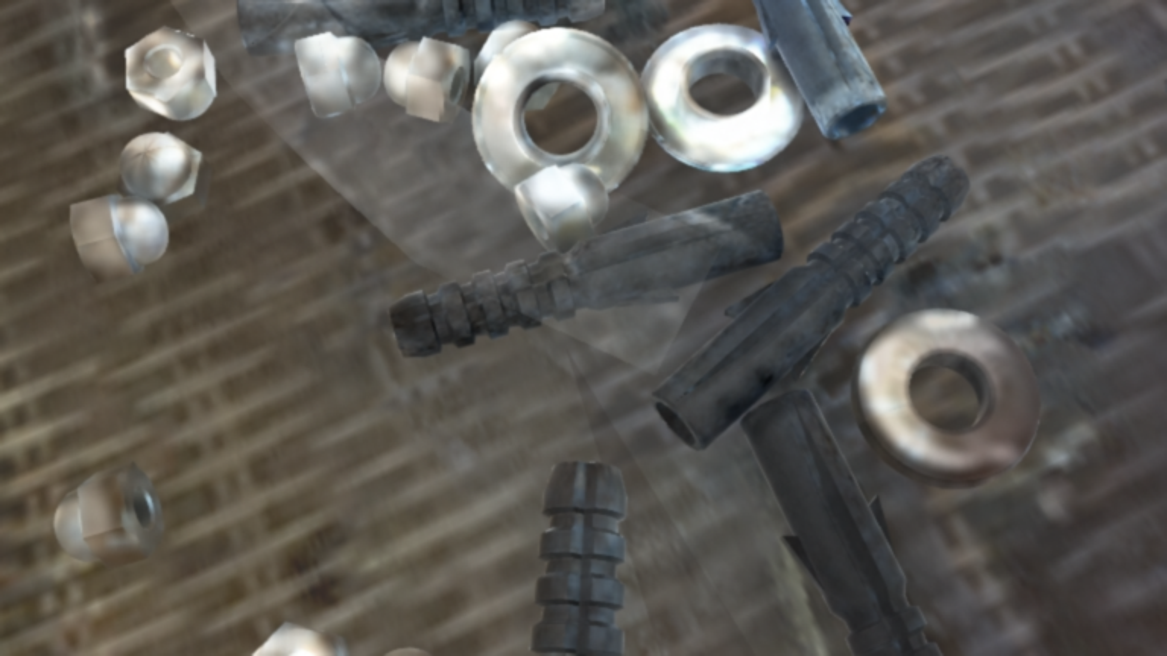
Compare the depth of the silver washer at <503, 111> and the wall plug at <576, 497>. Which is farther? Tell me briefly.
Probably the silver washer.
To pick up the cap nut at <110, 524>, how wide is it across? Tell me briefly.
The cap nut at <110, 524>: about 1.3 cm.
How far does the washer at <701, 47> lie from the point of view of this shot? Tell me briefly.
Depth: 16.9 cm.
If I'm looking through this camera, how far away is the cap nut at <110, 524>? Tell me briefly.
Close to 13.5 cm.
